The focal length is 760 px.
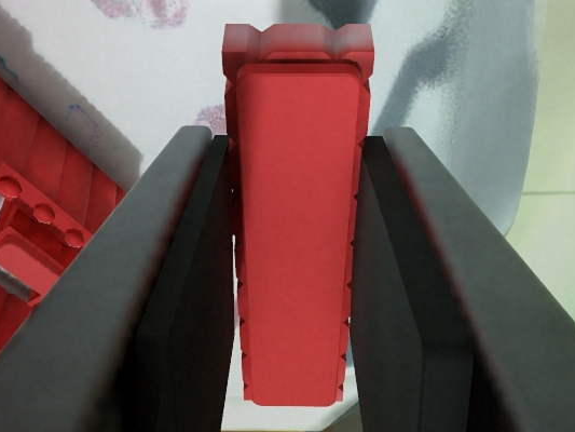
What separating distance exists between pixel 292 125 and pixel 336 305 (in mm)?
30

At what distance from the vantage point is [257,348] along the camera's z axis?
4.32 inches

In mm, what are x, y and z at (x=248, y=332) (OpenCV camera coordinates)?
(-6, 16, 108)

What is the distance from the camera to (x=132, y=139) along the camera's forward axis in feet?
0.533

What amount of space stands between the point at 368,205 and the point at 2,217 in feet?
0.302

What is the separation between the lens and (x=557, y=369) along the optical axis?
0.042 meters

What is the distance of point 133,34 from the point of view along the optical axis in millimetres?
145

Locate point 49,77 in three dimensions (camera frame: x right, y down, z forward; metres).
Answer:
(-0.048, -0.028, 0.152)

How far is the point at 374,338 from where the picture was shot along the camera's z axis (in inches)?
2.84

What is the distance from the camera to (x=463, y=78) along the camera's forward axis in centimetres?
15.2

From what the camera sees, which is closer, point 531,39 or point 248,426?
point 531,39

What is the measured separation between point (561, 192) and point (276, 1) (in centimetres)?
115.9

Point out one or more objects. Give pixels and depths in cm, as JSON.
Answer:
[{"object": "long red brick", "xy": [300, 350], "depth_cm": 11.0}]

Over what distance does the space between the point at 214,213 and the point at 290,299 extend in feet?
0.103

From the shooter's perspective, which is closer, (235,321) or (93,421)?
(93,421)

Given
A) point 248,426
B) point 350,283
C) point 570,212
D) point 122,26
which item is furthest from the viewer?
point 570,212

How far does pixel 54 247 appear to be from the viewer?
146 mm

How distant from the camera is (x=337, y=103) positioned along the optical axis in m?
0.081
